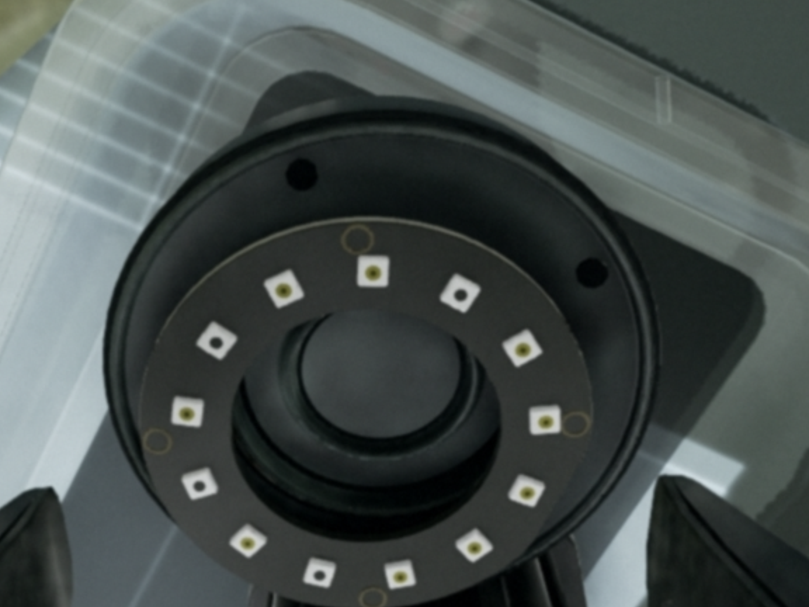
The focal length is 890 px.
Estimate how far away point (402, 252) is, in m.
0.105
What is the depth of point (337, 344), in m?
0.118
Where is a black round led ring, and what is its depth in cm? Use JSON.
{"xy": [253, 292], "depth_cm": 10.6}
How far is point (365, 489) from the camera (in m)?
0.125
